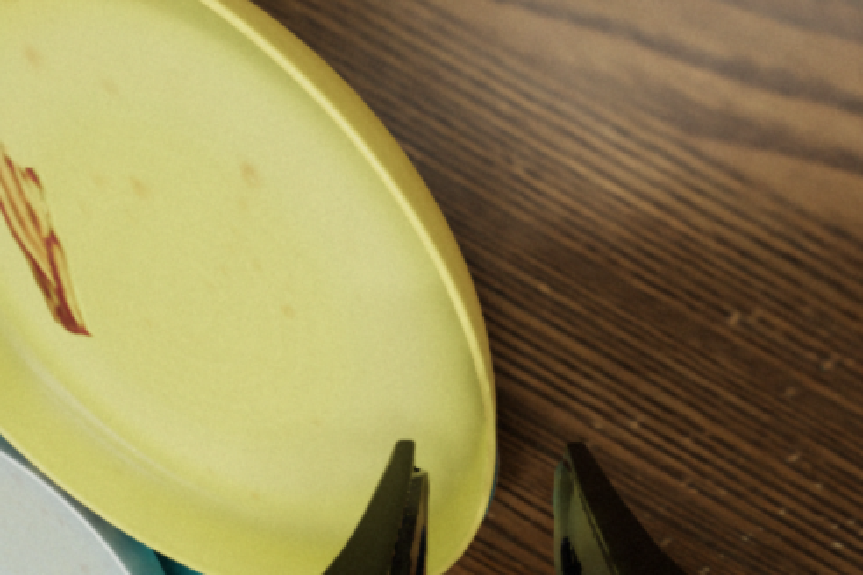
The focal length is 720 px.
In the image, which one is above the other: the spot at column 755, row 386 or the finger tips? the spot at column 755, row 386
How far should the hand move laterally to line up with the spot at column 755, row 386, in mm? right by 62 mm
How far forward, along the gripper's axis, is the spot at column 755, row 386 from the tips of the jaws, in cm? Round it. 3 cm
